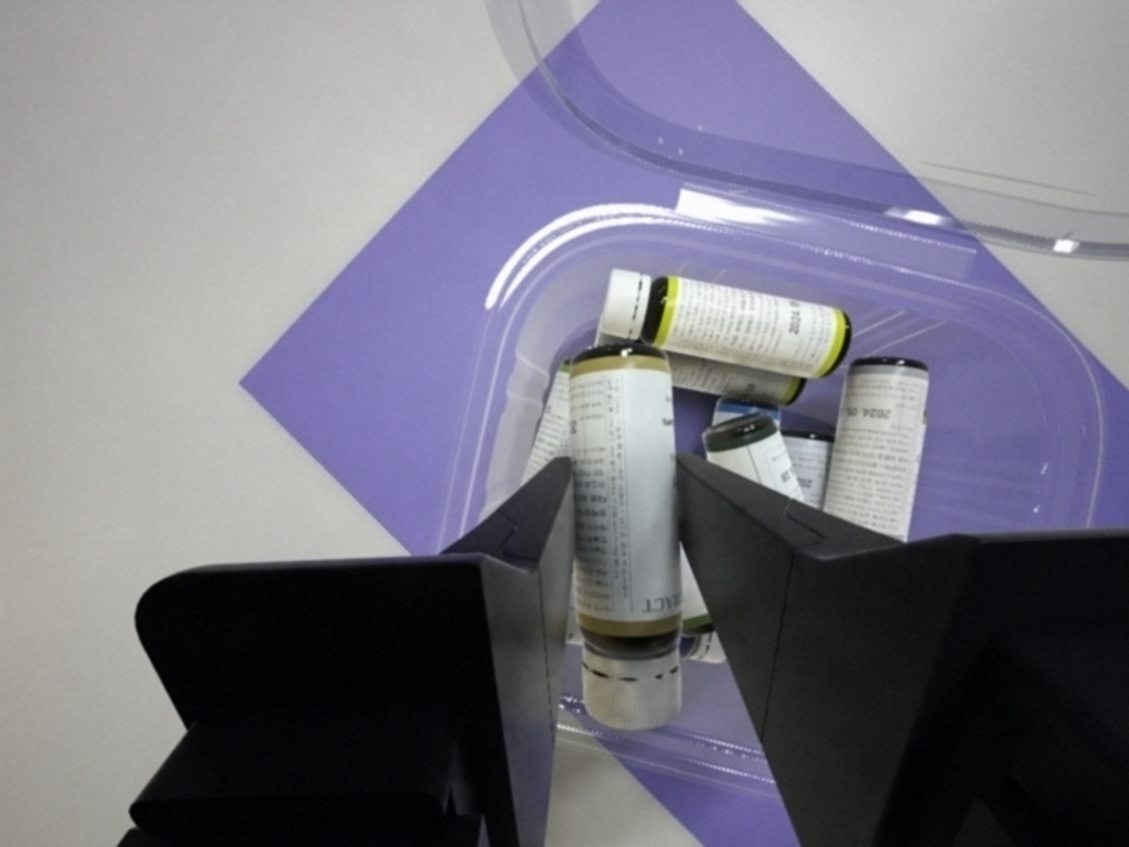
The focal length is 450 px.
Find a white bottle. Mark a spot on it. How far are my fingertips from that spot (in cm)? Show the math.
Where the fingertips would meet: at (611, 476), depth ≈ 11.1 cm
White bottle: at (624, 554), depth ≈ 9.1 cm
Forward = object depth - fingertip depth = 9.1 - 11.1 = -2.0 cm
Right of the fingertips ≈ 0.1 cm
Down from the fingertips ≈ 1.3 cm
Straight-line distance = sqrt(forward^2 + right^2 + down^2) = sqrt((-2.0)^2 + 0.1^2 + 1.3^2) = 2.4 cm
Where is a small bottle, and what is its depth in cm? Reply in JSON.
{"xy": [869, 474], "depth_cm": 14.7}
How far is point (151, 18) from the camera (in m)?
0.192
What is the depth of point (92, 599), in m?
0.194
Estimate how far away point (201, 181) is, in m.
0.192
